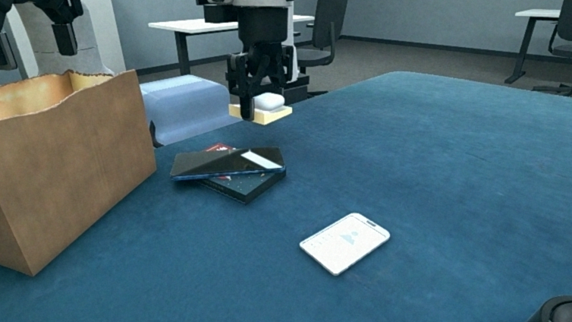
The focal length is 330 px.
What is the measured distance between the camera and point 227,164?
48.7 centimetres

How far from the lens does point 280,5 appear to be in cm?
44.7

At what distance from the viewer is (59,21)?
39.4 centimetres

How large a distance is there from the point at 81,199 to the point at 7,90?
17.7 cm

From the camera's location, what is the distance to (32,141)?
0.31 metres

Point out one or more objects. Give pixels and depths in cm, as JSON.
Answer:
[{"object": "white card holder", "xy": [363, 237], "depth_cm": 38.3}, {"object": "flat sailboat box", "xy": [223, 185], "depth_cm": 45.2}, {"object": "white earbud case", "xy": [262, 101], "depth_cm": 52.9}, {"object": "brown cardboard box", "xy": [1, 184], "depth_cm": 29.1}, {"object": "black phone", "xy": [231, 162], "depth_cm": 49.3}]

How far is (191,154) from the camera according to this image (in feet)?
1.69

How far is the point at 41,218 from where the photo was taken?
0.33 metres

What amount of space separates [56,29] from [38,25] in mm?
232

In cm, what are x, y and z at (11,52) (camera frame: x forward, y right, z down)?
(33.6, -28.6, -11.3)

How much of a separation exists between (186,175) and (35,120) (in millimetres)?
189

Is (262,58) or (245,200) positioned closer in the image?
(245,200)

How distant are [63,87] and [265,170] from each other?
0.33 metres

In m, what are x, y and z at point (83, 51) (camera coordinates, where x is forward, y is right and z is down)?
(0.611, -0.381, -0.207)

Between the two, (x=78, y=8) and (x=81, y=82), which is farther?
(x=81, y=82)

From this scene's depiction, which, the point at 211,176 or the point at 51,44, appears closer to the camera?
the point at 211,176

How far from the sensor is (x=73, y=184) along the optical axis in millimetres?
366

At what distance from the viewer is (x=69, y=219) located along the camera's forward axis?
0.37 m
